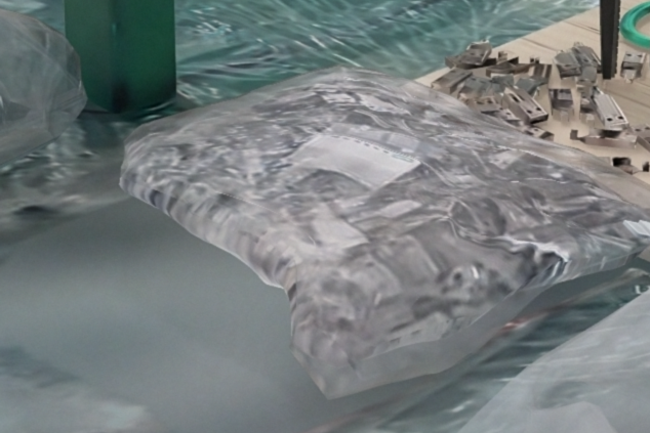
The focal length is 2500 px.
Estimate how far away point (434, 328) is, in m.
1.090
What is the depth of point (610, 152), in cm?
131.4
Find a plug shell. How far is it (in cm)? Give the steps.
Position in the image: (595, 133)
Endpoints: (570, 134), (636, 141)
Size in the image = √((636 − 570)² + (141 − 134)²) = 66 px
Real size ≈ 3.6 cm
Depth = focal length × real size / size in the image = 2500 × 3.6 / 66 = 136.4 cm
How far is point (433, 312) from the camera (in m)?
1.092
